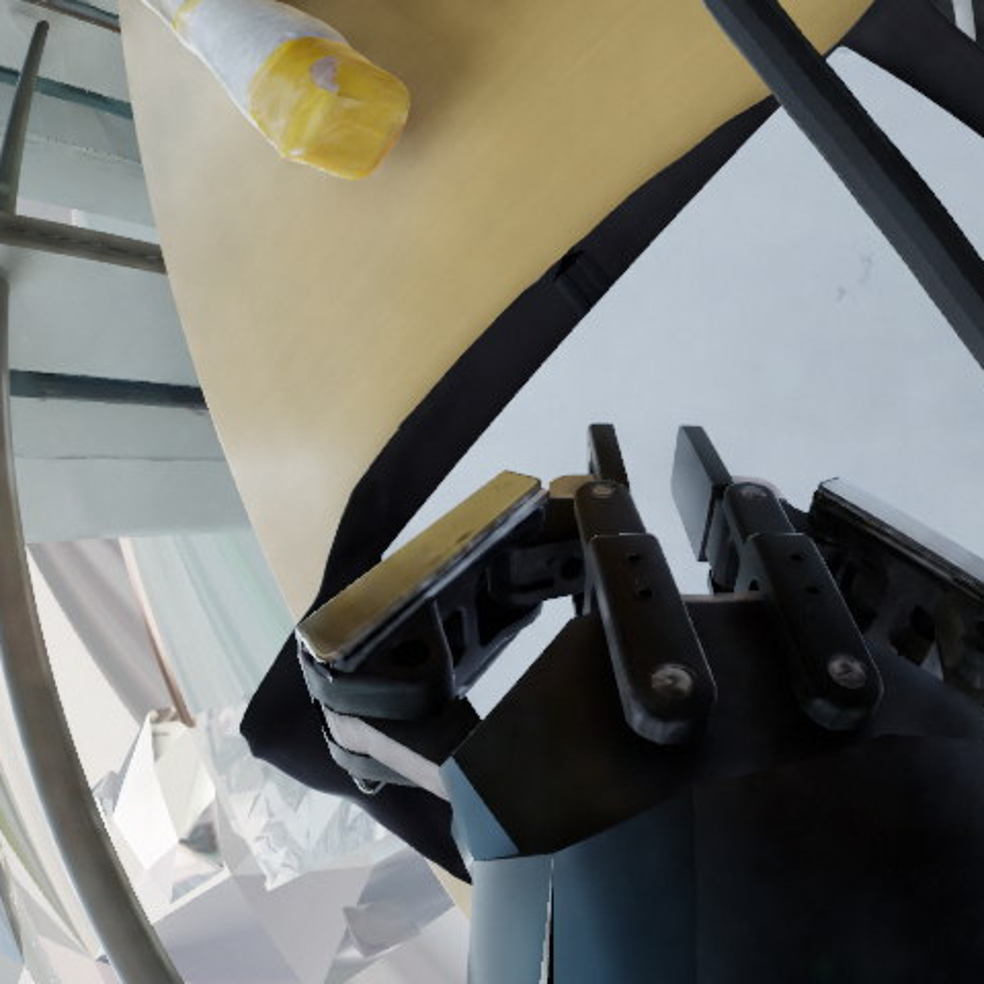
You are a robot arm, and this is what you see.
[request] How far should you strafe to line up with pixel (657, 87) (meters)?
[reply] 0.024 to the right
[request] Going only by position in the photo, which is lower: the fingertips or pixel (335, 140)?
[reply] the fingertips
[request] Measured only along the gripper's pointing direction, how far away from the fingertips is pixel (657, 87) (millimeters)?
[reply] 136
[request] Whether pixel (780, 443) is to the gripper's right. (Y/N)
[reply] Y
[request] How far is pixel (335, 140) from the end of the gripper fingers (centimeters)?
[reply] 22.7
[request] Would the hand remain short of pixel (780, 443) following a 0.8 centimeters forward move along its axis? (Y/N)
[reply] Y
